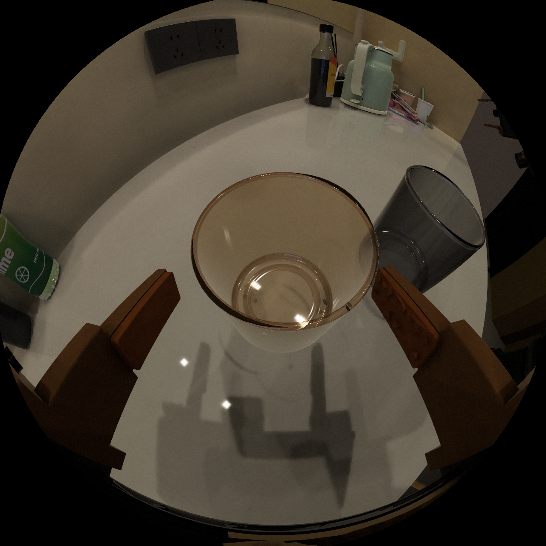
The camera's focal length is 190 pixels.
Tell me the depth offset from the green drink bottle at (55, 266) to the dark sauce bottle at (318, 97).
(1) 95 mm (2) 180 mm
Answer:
2
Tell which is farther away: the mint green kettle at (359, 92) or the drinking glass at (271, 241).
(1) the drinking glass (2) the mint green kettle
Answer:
2
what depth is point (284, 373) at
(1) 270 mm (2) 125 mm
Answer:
2
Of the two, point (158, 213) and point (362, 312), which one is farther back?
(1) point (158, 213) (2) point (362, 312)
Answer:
1
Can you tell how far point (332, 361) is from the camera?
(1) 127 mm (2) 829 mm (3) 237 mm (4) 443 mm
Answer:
1
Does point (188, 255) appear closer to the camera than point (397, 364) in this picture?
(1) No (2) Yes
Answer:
1
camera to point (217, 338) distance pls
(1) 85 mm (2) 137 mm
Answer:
2
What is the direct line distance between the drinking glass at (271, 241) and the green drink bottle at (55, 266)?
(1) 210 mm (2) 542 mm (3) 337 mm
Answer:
3
